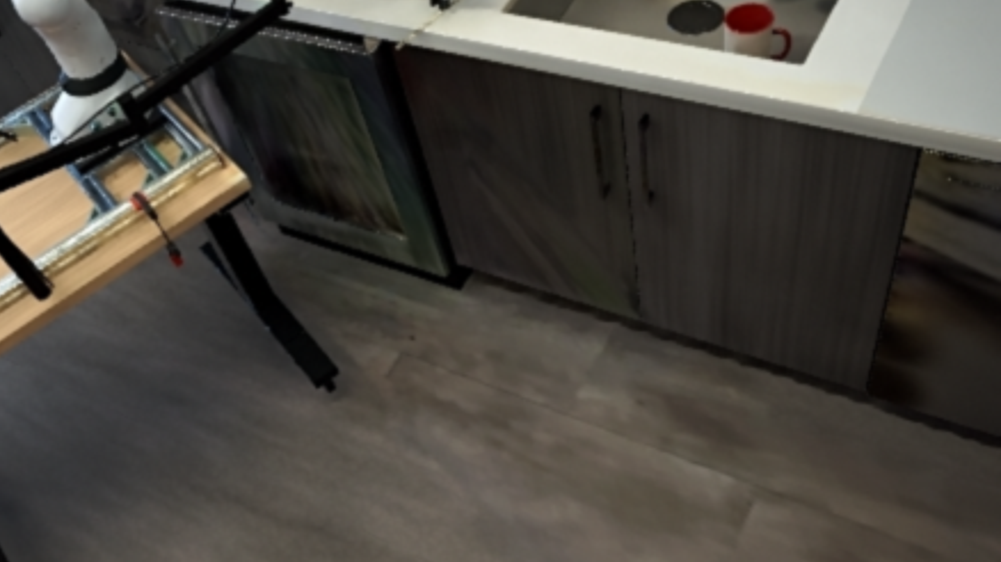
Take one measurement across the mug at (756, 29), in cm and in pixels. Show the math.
Actual size ≈ 12.1 cm
Opposite edges: (724, 24), (790, 36)
Size in the image = √((790 − 724)² + (36 − 24)²) = 67 px
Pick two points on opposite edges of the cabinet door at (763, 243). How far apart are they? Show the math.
Actual size ≈ 49.2 cm
Opposite edges: (633, 217), (893, 269)
Size in the image = √((893 − 633)² + (269 − 217)²) = 265 px
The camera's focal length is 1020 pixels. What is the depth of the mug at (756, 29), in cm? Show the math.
Distance = focal length × actual size ÷ size in the image = 1020 × 12.1 ÷ 67 = 184.2 cm
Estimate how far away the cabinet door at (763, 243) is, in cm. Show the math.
Distance = focal length × actual size ÷ size in the image = 1020 × 49.2 ÷ 265 = 189.4 cm
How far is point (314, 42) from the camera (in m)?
2.088
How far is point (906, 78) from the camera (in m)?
1.595
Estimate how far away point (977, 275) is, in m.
1.702
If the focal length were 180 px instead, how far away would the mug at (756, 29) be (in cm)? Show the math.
Distance = focal length × actual size ÷ size in the image = 180 × 12.1 ÷ 67 = 32.5 cm
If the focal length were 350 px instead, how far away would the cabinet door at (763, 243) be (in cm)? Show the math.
Distance = focal length × actual size ÷ size in the image = 350 × 49.2 ÷ 265 = 65.0 cm
